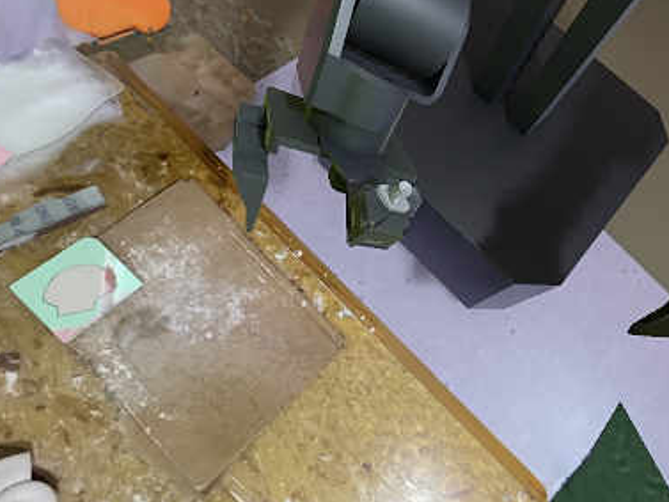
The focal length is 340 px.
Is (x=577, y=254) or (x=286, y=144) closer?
(x=286, y=144)

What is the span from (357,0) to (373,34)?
0.054 feet

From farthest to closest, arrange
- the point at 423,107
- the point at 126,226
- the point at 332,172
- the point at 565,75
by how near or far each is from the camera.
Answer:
the point at 423,107
the point at 565,75
the point at 126,226
the point at 332,172

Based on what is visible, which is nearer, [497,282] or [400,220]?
[400,220]

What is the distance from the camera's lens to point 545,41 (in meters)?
0.718

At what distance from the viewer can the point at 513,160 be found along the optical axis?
0.601 meters

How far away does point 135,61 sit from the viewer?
0.940m

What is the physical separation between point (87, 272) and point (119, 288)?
3.7 cm

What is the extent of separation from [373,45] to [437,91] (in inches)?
1.81

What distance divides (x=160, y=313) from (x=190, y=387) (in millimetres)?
88

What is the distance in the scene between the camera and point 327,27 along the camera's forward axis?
0.178 m

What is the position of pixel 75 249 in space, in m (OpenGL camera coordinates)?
(-0.257, 0.001, -0.428)

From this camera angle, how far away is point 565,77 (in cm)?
49.5

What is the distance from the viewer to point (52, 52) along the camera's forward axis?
0.542 m

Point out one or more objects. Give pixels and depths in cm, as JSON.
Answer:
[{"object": "brown mat", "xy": [224, 380], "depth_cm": 39.7}]

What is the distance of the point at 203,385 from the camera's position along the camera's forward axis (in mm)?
395

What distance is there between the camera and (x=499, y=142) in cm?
61.5

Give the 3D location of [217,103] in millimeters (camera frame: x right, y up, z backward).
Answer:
(-252, 348, -902)
